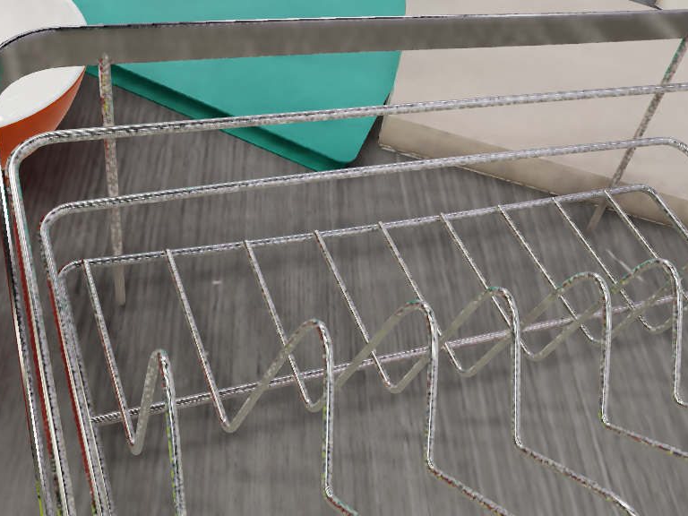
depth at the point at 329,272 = 13.1 inches.
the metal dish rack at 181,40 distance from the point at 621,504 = 7.0 inches.
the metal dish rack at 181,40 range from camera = 9.2 inches.
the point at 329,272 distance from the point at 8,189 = 5.9 inches.
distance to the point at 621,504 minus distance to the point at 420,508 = -3.6 inches.
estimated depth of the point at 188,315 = 10.4 inches.
